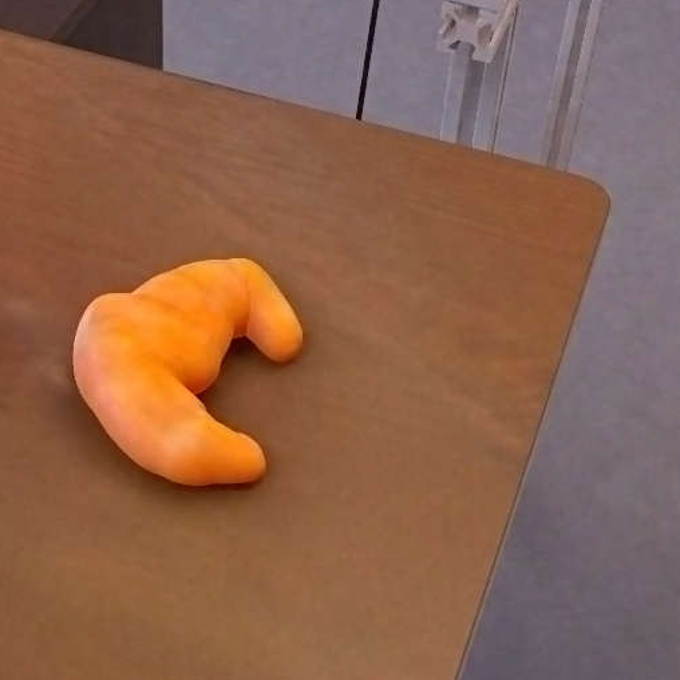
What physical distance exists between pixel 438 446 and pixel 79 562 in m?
0.09

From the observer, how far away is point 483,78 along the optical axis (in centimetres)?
59.8

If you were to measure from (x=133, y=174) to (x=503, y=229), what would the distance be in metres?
0.10

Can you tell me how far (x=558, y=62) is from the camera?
1.01 metres

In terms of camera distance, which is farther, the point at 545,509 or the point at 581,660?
the point at 545,509

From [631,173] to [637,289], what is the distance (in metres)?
0.18

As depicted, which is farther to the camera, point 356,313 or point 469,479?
point 356,313

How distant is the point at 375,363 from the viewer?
39.2 centimetres

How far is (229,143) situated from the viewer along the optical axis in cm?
45.0

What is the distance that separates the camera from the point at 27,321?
39.4 centimetres

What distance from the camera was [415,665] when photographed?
33.0 cm

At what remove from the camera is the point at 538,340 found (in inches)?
15.84

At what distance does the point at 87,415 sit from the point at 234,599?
62 mm

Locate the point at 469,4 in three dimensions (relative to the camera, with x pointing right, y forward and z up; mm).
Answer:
(44, 545, 114)

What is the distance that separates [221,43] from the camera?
5.722 feet

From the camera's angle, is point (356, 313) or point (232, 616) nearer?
point (232, 616)

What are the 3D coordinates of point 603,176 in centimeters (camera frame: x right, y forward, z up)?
(26.7, 162.8, 16.7)
